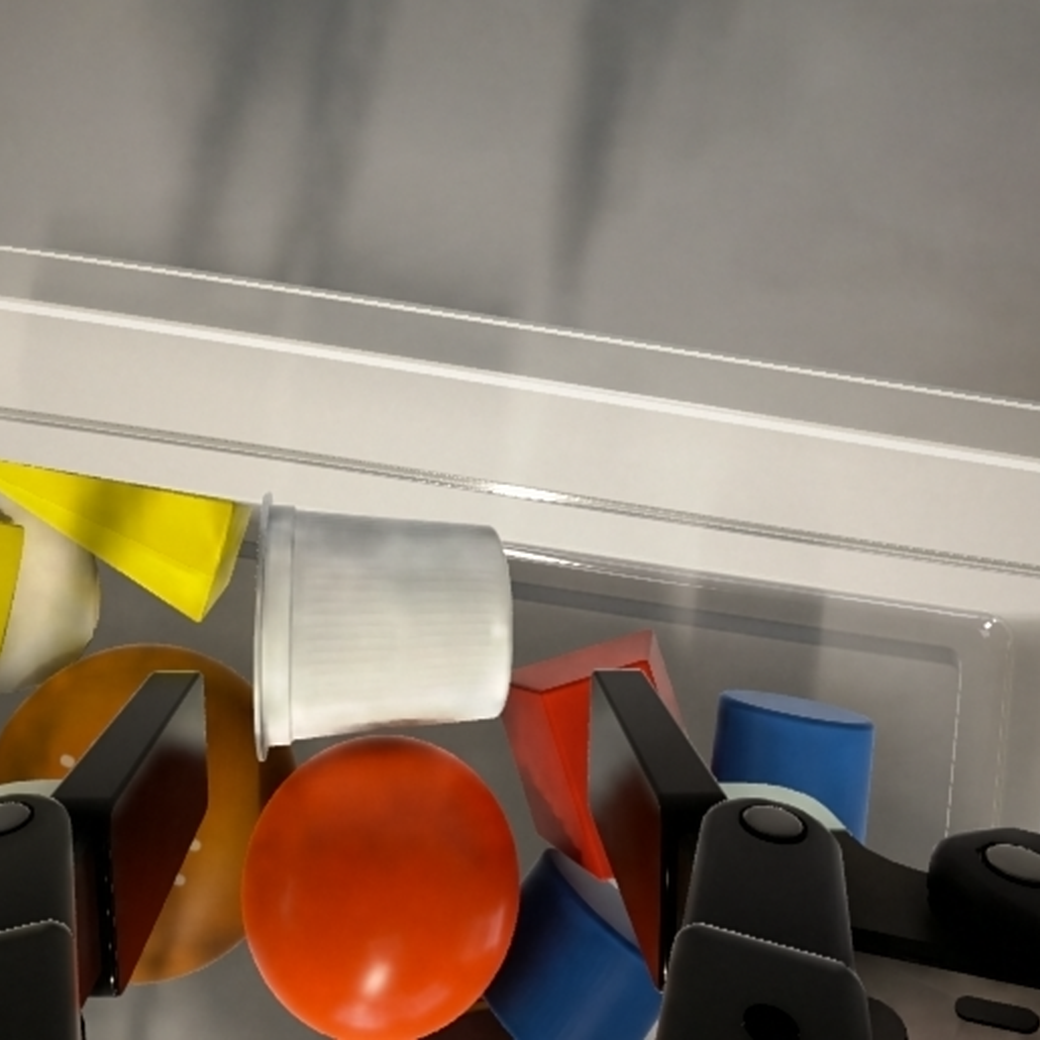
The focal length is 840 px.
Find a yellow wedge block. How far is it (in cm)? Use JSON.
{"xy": [136, 530], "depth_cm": 16.2}
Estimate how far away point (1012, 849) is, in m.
0.071
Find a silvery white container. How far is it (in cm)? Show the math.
Location: (423, 604)
Edges: (254, 626), (512, 626)
Span in pixels = 512 − 254 = 258 px
Physical span ≈ 4.5 cm
Depth = focal length × physical span ÷ span in pixels = 840 × 4.5 ÷ 258 = 14.7 cm
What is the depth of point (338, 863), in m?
0.137
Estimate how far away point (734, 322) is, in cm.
19.7
